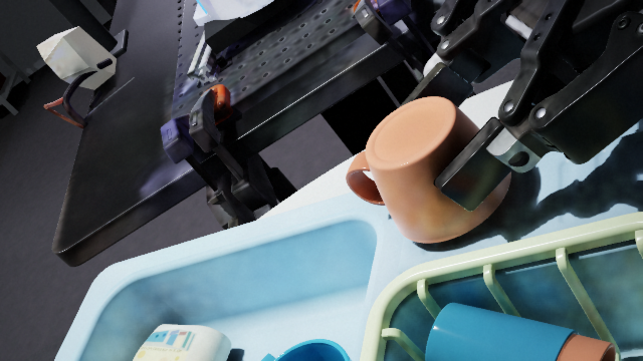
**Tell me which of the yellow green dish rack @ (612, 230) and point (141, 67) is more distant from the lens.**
Point (141, 67).

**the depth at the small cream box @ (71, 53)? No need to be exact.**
About 104 centimeters.

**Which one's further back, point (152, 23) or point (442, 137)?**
Point (152, 23).

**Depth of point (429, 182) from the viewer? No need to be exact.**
About 35 centimeters.

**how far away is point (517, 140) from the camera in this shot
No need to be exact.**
About 33 centimeters.

